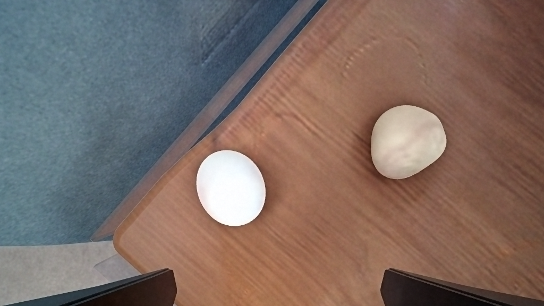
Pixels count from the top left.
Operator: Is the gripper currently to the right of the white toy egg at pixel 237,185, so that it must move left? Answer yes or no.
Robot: yes
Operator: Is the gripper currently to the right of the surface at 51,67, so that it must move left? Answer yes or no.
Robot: yes
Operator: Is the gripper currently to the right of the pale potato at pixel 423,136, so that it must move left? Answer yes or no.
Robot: no
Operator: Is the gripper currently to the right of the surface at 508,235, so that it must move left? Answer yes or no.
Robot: no
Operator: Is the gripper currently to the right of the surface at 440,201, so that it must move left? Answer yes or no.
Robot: no
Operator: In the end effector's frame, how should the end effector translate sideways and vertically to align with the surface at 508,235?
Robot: right by 16.7 centimetres and down by 6.9 centimetres
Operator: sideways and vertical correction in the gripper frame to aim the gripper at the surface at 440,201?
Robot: right by 11.9 centimetres and down by 4.9 centimetres
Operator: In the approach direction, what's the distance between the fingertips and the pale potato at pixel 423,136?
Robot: 10.2 centimetres
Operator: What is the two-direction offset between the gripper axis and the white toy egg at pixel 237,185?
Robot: left by 2.3 centimetres and down by 1.6 centimetres
